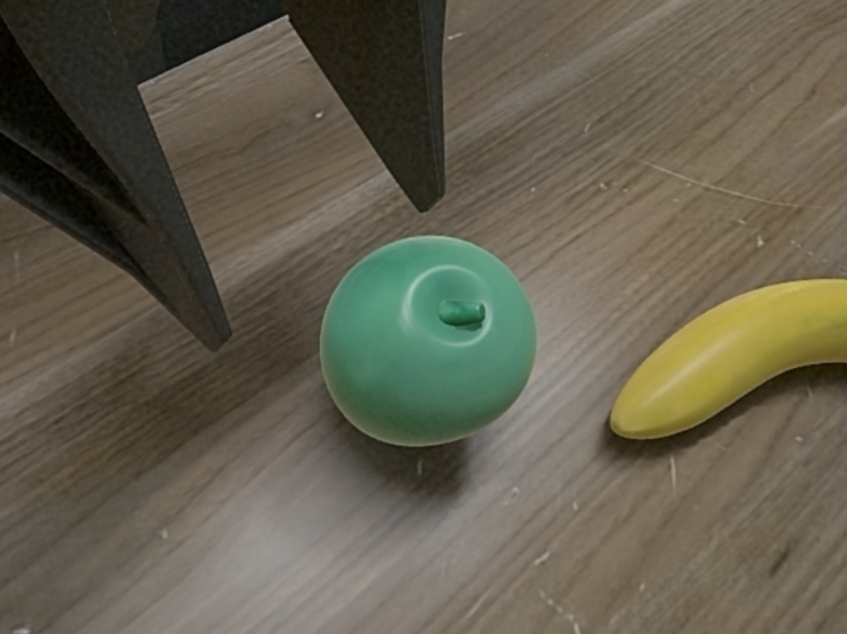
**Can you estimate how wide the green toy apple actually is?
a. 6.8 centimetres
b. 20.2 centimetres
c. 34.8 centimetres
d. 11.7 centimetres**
a

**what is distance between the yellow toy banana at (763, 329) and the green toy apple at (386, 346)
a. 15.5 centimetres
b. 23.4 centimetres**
a

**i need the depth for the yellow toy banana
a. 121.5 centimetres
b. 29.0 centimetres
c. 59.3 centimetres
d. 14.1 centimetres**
b

